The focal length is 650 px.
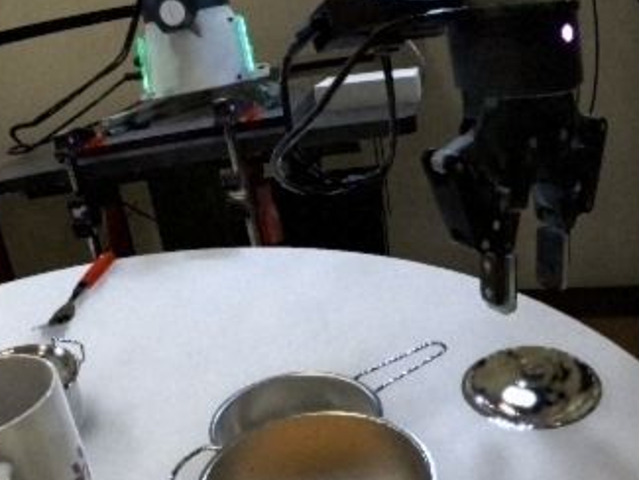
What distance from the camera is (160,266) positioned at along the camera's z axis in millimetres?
689

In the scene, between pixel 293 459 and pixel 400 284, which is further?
pixel 400 284

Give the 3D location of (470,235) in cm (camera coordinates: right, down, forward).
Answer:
(8.0, -0.3, 33.8)

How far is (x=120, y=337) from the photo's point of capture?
53.5cm

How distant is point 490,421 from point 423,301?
17.0cm

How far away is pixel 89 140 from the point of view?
0.77 m

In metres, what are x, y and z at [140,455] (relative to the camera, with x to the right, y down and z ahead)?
(-0.108, 0.133, 0.373)

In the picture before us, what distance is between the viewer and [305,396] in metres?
0.40

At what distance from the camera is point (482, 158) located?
0.34 meters

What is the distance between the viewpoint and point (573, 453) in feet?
1.09

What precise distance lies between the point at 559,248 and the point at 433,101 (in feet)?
4.93

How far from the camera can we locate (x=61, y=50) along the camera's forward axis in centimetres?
193.5

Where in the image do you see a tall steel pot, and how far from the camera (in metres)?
(382, 455), 0.278 metres

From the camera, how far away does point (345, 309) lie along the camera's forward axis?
53.5 centimetres

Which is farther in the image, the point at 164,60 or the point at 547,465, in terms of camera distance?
the point at 164,60

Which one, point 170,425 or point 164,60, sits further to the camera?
point 164,60

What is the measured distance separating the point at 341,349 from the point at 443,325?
8.2 cm

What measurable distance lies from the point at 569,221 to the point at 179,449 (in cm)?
27.4
